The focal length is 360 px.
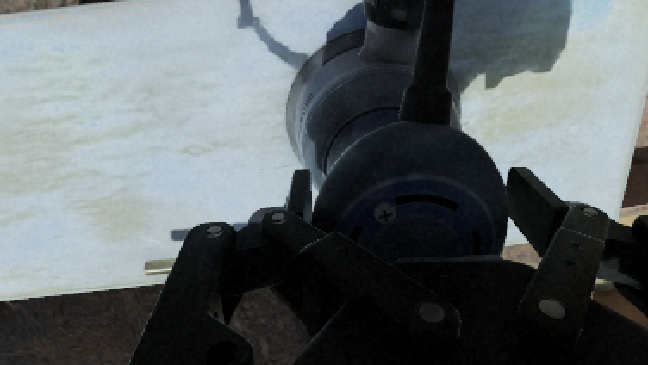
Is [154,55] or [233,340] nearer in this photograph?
[233,340]

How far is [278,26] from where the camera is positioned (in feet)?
0.744

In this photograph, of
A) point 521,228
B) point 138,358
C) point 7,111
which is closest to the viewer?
point 138,358

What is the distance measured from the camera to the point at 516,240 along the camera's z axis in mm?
294

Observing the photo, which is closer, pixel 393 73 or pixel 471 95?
pixel 393 73

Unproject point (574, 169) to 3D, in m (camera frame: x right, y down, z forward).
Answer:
(0.195, -0.010, 0.262)

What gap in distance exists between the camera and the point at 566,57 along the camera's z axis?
226mm

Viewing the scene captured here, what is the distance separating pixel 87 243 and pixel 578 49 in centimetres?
39.5

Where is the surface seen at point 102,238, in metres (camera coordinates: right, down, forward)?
(-0.176, 0.044, 0.306)

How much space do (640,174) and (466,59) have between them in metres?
0.626

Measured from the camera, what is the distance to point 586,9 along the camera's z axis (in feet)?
0.696

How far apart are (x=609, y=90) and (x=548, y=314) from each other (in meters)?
0.245

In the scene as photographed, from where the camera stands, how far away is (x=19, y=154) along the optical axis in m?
0.275

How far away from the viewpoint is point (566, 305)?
0.072 m

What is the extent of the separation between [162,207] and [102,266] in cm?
8.2

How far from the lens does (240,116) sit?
0.836 ft

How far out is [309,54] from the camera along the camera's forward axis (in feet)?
0.766

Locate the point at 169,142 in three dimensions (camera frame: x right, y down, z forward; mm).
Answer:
(-109, -30, 266)

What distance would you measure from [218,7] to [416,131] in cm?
17.6

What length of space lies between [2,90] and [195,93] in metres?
0.126

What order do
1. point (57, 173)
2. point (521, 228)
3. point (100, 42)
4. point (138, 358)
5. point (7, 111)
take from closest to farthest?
1. point (138, 358)
2. point (521, 228)
3. point (100, 42)
4. point (7, 111)
5. point (57, 173)

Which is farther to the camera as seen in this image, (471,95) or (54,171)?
(54,171)

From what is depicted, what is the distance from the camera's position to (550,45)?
223 millimetres
